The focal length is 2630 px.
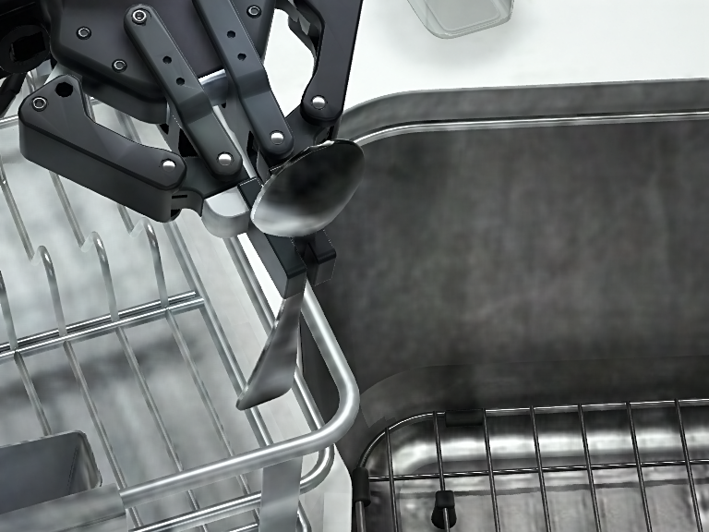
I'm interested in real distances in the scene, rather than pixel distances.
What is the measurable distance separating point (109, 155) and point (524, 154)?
513 mm

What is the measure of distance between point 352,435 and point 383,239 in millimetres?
125

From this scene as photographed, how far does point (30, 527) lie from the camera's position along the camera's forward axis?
0.97 m

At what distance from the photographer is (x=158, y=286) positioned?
1173 mm

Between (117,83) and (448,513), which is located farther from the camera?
(448,513)

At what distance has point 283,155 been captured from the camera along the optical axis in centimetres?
86.8

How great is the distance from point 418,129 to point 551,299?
145 millimetres

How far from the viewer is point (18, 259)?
123.2 centimetres

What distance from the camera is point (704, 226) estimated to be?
1.39 m

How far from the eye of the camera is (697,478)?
1.44m

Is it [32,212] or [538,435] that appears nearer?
[32,212]

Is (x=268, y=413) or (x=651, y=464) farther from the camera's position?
(x=651, y=464)

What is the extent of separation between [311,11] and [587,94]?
450 mm

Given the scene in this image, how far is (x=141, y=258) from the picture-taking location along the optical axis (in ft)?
4.05

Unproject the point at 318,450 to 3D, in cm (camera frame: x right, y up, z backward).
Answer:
(-1.4, -7.1, -100.7)

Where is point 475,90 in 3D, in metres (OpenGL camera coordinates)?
(0.061, 0.088, -1.313)

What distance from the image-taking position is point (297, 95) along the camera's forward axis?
4.293ft
